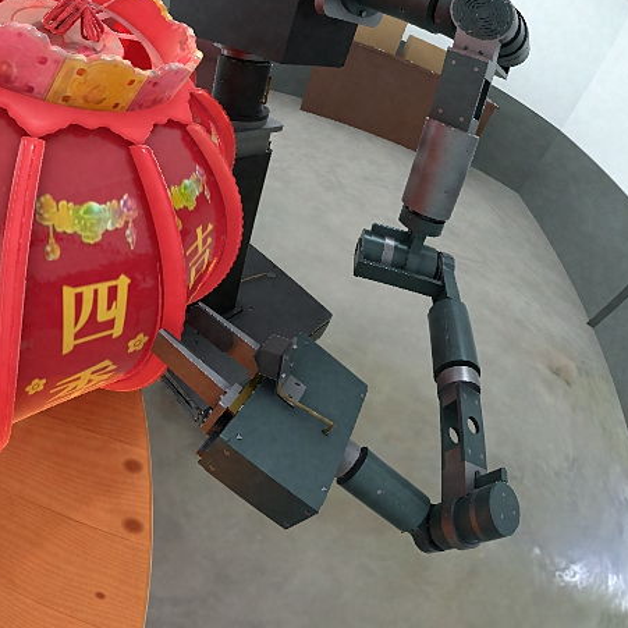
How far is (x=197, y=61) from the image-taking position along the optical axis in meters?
0.264

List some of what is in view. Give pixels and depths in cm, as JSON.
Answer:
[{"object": "red lantern", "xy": [116, 202], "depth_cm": 21.5}]

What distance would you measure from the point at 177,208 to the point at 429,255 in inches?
13.01

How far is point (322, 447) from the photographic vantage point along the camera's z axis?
0.257 meters

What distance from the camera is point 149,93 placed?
22.3cm

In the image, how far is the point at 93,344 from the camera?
0.230 meters

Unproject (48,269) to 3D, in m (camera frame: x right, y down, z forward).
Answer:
(-0.152, -0.032, 0.176)

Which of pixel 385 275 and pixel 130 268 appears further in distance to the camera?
pixel 385 275

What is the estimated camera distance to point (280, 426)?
0.815 feet

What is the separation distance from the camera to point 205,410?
2.955 ft

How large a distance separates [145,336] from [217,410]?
0.095 metres

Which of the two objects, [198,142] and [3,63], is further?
[198,142]

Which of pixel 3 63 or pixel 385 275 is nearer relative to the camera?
pixel 3 63

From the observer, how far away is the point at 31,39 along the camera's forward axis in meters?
0.126

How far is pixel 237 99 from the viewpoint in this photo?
60.5cm

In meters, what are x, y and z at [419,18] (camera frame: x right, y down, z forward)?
(0.146, -0.380, 0.362)

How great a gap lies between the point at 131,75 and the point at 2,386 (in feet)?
0.694

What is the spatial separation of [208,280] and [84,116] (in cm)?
26.6
